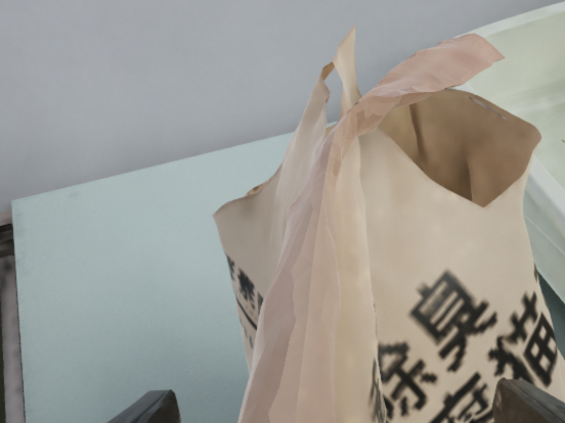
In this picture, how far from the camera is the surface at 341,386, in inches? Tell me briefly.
The surface at 341,386 lies at roughly 4.6 inches from the camera.
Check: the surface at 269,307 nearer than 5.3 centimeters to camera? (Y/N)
N
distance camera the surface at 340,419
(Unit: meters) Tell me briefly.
The depth of the surface at 340,419 is 0.114 meters.
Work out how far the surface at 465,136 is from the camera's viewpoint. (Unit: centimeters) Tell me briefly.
The distance between the lens and the surface at 465,136 is 26.6 centimeters.
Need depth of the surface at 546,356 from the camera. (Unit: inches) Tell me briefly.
The camera is separated from the surface at 546,356 by 8.2 inches.
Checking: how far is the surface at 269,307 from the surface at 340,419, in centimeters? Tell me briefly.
Going straight from the surface at 269,307 to the surface at 340,419 covers 3.6 centimeters.
